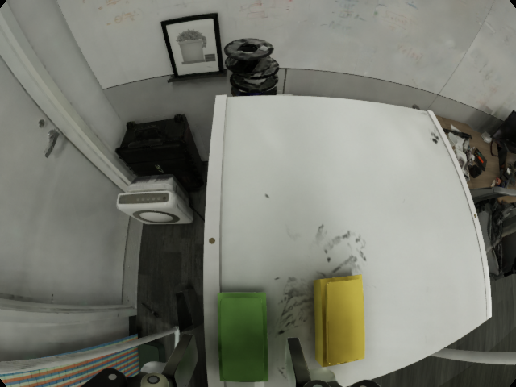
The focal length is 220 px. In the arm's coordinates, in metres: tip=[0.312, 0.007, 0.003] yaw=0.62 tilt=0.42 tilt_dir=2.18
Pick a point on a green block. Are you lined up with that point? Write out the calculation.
Green block: pixel (244, 328)
Going straight down, the gripper lands at: (241, 344)
Offset right in the image ≈ 0.002 m
Offset up in the image ≈ 0.011 m
Image right, in the arm's axes = (cos(yaw), sin(yaw)) = (cos(0.62), sin(0.62)) = (0.814, 0.581)
Image up, in the arm's axes = (-sin(yaw), cos(yaw)) = (-0.581, 0.814)
Move = offset right × image right + offset up × image up = 0.002 × (0.814, 0.581) + 0.011 × (-0.581, 0.814) = (-0.005, 0.010) m
Target = tip + move = (0.312, 0.007) + (-0.005, 0.010) = (0.307, 0.017) m
Length of the move = √((-0.005)² + 0.010²) = 0.011 m
Lined up (within 0.02 m)? 0.011 < 0.02, so yes
